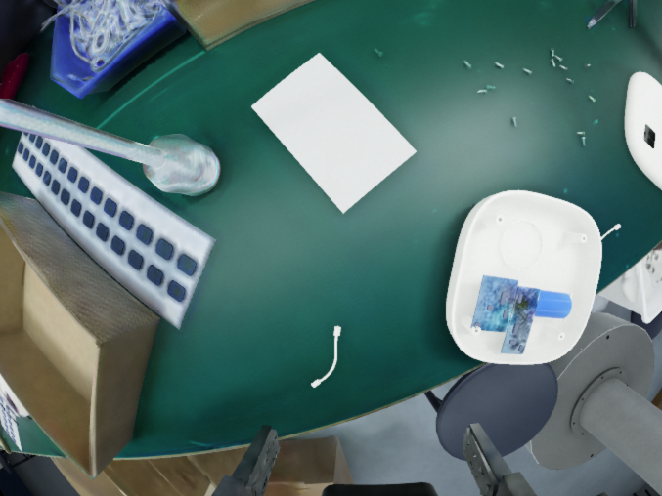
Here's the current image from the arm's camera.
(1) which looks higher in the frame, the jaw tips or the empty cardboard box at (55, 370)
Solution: The empty cardboard box at (55, 370).
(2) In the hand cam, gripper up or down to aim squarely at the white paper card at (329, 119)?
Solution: Up.
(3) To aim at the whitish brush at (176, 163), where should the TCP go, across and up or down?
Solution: 10.2 cm to the left; 13.0 cm up.
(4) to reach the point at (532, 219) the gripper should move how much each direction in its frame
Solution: 11.2 cm to the right; 10.0 cm up; 8.0 cm forward.
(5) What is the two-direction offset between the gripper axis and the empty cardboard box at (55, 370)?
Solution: 33.8 cm to the left; 5.8 cm down.
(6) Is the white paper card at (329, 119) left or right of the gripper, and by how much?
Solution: 2.6 cm to the left.
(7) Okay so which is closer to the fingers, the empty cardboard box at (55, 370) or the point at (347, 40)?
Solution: The point at (347, 40).
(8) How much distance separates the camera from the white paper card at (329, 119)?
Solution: About 18.6 cm.
